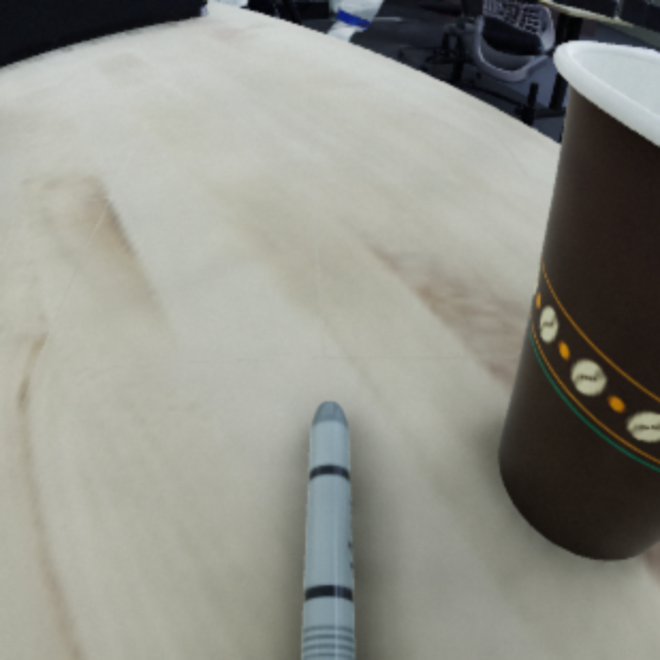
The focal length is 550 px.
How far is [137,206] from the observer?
0.248m

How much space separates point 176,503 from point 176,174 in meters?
0.193

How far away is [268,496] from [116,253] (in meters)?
0.135

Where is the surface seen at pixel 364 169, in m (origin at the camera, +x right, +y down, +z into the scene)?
(0.018, -0.084, 0.278)

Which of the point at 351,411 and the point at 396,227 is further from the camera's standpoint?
the point at 396,227

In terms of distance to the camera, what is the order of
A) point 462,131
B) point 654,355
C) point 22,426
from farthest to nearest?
point 462,131 > point 22,426 > point 654,355

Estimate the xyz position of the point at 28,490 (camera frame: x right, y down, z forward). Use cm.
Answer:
(-8.6, 4.2, 13.4)

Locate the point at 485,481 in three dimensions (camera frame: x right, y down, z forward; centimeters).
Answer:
(4.3, 4.1, 14.2)

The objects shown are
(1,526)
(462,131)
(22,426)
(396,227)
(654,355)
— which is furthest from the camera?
(462,131)

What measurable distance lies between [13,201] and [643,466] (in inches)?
12.02

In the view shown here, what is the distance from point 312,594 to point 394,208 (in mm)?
184

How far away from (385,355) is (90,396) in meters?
0.095

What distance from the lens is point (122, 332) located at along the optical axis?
182mm

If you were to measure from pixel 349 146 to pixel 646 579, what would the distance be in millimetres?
259

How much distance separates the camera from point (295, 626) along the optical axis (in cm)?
11.0

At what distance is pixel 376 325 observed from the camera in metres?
0.187

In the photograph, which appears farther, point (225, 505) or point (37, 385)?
point (37, 385)

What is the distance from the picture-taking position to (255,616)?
112 millimetres

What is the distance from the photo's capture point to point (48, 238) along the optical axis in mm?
231

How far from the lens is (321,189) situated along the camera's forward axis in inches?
10.22

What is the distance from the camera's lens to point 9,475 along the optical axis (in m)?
0.137

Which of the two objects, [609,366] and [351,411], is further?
[351,411]

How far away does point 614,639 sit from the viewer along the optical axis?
0.353ft
